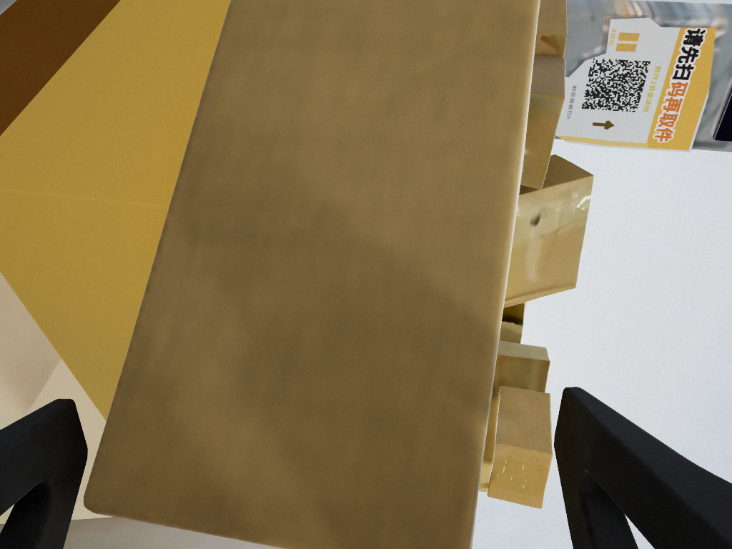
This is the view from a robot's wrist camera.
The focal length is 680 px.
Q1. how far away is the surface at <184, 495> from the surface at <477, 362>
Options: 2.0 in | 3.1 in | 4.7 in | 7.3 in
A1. 2.0 in

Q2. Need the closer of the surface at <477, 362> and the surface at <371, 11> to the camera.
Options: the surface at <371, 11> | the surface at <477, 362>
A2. the surface at <477, 362>

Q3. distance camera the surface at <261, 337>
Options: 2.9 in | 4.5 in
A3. 4.5 in

